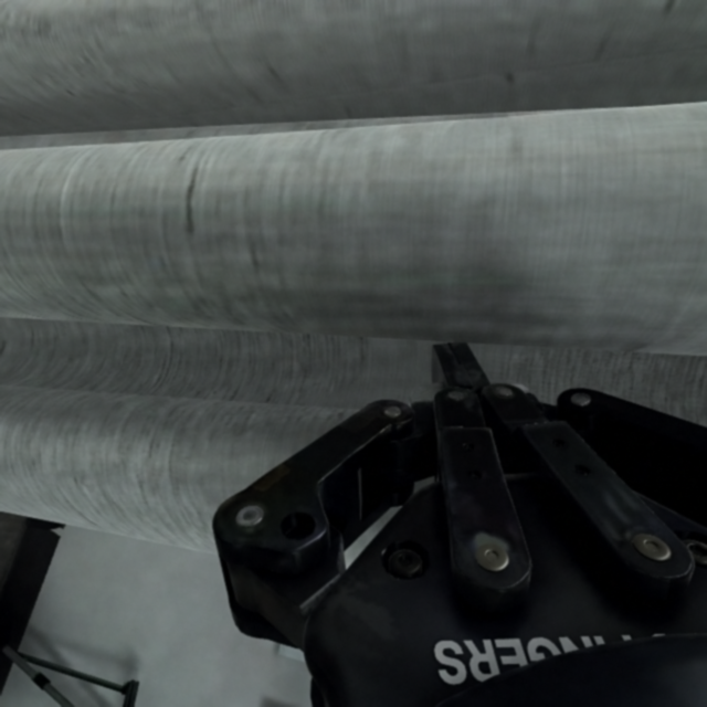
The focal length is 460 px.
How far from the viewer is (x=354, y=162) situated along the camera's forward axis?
113mm

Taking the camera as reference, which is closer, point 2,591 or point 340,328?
point 340,328

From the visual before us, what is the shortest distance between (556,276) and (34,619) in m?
1.85

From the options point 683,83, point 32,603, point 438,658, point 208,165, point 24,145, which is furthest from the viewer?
point 32,603

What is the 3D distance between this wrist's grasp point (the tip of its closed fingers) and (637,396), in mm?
127

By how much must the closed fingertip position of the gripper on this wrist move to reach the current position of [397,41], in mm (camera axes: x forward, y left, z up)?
(42, 15, 151)

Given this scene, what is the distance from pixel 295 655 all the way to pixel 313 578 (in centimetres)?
130.8

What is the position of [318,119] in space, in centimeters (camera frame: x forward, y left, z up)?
(29.2, 2.2, 14.8)

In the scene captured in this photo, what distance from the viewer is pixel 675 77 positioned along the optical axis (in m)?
0.23

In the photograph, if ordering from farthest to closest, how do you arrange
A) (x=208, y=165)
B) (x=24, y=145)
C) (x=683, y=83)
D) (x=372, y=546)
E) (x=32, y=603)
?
(x=32, y=603), (x=24, y=145), (x=683, y=83), (x=208, y=165), (x=372, y=546)

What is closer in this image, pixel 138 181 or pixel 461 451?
pixel 461 451

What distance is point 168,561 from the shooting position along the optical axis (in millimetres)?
1376

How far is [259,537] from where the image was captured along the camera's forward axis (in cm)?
8.4

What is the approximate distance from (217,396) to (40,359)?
6.17 inches

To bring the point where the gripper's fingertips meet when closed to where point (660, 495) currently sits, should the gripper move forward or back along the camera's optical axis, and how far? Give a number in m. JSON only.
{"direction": "back", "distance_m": 0.064}

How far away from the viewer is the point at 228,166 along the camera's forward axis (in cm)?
12.1

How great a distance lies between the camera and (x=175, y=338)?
1.014 feet

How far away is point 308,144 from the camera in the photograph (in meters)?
0.12

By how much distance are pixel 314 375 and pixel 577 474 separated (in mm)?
205

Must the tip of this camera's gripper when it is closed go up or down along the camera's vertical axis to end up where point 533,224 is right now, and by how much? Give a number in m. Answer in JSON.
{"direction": "up", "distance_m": 0.034}

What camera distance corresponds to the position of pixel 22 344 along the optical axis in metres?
0.35

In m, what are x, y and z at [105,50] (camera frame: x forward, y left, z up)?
(0.239, 0.129, 0.158)

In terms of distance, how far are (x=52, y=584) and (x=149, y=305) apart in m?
1.73

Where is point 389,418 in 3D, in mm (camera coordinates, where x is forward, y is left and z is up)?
(119, -9, -17)

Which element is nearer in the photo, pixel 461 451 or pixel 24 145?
pixel 461 451

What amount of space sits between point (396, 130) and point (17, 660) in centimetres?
173.5

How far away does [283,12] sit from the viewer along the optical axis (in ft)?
0.69
